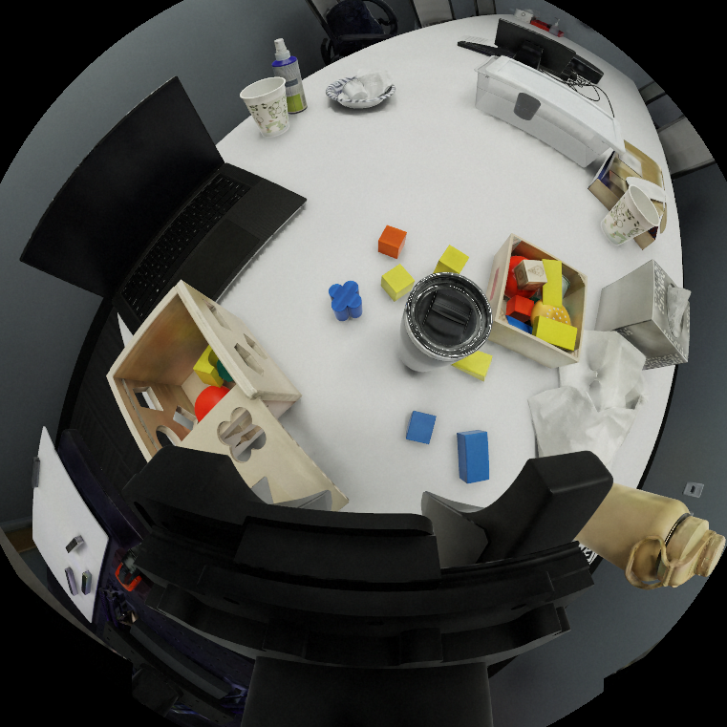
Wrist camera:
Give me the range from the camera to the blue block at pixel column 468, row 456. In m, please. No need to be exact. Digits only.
0.30
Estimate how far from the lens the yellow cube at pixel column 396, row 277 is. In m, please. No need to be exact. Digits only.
0.33
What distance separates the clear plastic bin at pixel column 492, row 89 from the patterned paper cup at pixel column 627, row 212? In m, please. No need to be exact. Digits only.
0.37
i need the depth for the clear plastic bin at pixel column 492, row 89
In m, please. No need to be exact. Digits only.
0.34
